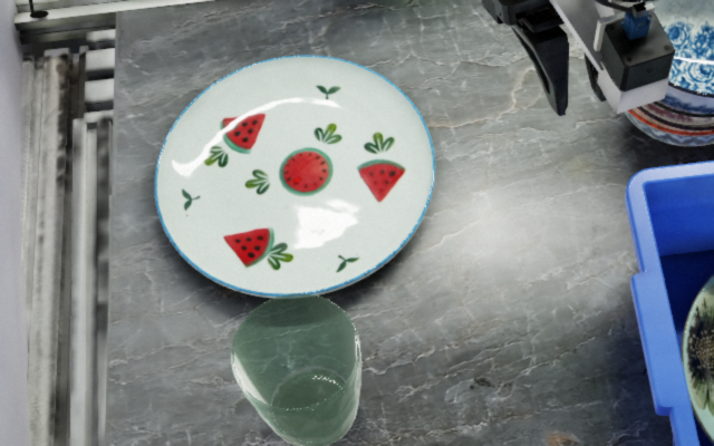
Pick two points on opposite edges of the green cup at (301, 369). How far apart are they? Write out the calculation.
Actual size ≈ 8.2 cm
Edges: (232, 369), (361, 369)
Size in the image = 361 − 232 = 129 px
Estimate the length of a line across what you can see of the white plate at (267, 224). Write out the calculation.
Actual size ≈ 20.7 cm
Edges: (154, 183), (434, 168)
Size in the image = √((434 − 154)² + (183 − 168)²) = 280 px
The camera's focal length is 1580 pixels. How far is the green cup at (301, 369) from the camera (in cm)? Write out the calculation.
Distance = focal length × actual size ÷ size in the image = 1580 × 8.2 ÷ 129 = 100.4 cm
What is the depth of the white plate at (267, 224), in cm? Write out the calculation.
Distance = focal length × actual size ÷ size in the image = 1580 × 20.7 ÷ 280 = 116.8 cm
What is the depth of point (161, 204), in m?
1.15
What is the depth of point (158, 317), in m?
1.12
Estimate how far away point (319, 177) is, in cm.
116.1
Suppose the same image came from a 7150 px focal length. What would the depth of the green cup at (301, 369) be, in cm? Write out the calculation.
Distance = focal length × actual size ÷ size in the image = 7150 × 8.2 ÷ 129 = 454.5 cm
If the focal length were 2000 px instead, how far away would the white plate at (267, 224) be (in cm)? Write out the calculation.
Distance = focal length × actual size ÷ size in the image = 2000 × 20.7 ÷ 280 = 147.9 cm
